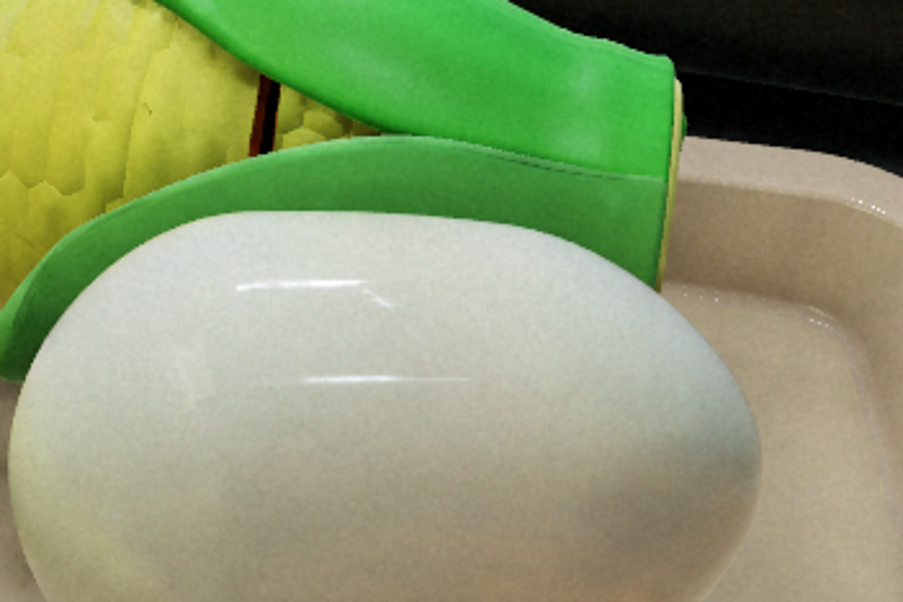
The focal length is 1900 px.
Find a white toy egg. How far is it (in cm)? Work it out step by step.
Position in the image: (353, 559)
Edges: (7, 469), (763, 469)
Size in pixels = 763 − 7 = 756 px
True size ≈ 5.4 cm
Distance = focal length × true size / size in pixels = 1900 × 5.4 / 756 = 13.6 cm
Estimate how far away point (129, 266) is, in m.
0.135
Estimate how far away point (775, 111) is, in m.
0.260
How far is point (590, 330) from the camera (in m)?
0.133
